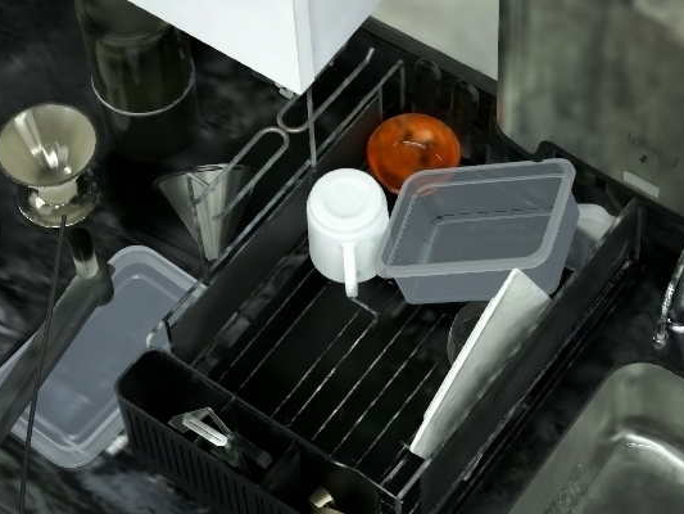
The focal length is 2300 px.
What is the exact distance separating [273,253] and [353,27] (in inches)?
15.24

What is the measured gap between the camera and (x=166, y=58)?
2.251 metres

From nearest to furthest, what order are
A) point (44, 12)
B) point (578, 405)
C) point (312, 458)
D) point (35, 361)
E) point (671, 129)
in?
point (35, 361) → point (671, 129) → point (312, 458) → point (578, 405) → point (44, 12)

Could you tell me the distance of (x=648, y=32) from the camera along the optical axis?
172.0 cm

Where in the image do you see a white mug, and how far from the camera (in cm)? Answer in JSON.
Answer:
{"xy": [358, 225], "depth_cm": 213.9}

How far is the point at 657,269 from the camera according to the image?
89.89 inches

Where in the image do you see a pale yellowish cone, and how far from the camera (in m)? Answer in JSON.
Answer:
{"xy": [40, 152], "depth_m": 2.340}

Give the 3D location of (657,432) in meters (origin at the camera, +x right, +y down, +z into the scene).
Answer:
(0.318, 0.177, 2.319)

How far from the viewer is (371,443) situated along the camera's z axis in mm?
2173

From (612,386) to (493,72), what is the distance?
331 mm

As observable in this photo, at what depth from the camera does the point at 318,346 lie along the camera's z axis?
7.333 feet

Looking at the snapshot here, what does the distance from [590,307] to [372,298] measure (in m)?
0.222

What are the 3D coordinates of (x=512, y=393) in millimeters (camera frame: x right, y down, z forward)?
(156, 125, 2105)

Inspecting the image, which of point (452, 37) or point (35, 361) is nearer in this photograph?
point (35, 361)

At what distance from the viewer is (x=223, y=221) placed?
226.6 centimetres

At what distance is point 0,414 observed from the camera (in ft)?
5.412

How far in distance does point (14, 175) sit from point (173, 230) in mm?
171

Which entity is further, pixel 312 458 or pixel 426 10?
pixel 426 10

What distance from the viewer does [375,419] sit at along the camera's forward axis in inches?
86.13

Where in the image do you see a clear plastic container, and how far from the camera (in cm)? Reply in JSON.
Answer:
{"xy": [445, 260], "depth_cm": 220.0}
